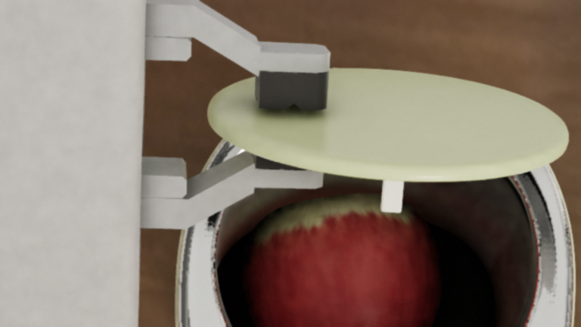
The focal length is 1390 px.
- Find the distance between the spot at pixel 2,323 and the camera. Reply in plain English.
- Close to 13.6 in.
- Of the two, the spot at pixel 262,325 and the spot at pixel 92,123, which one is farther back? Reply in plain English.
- The spot at pixel 262,325 is the more distant one.
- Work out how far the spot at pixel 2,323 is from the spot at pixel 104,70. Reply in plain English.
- My estimate is 2.7 in.
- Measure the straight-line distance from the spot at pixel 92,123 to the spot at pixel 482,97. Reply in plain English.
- 4.3 in or so.
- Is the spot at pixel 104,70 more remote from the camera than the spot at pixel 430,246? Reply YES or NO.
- NO
